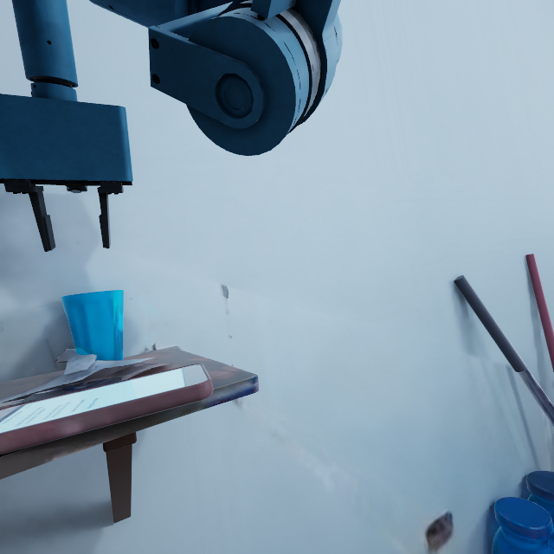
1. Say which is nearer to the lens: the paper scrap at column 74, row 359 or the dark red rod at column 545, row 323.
The paper scrap
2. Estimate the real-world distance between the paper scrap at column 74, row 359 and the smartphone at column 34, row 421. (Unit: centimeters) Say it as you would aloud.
Twenty-two centimetres
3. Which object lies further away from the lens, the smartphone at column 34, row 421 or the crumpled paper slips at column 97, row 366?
The crumpled paper slips
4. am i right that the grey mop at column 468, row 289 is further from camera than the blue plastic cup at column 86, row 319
Yes
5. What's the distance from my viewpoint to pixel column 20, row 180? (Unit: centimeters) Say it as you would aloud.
Thirty-five centimetres
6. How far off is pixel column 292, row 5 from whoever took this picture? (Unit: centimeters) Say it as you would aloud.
Nineteen centimetres
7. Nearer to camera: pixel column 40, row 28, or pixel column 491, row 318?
Pixel column 40, row 28
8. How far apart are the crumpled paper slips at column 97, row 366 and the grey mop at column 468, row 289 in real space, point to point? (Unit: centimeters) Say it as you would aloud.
Eighty-nine centimetres
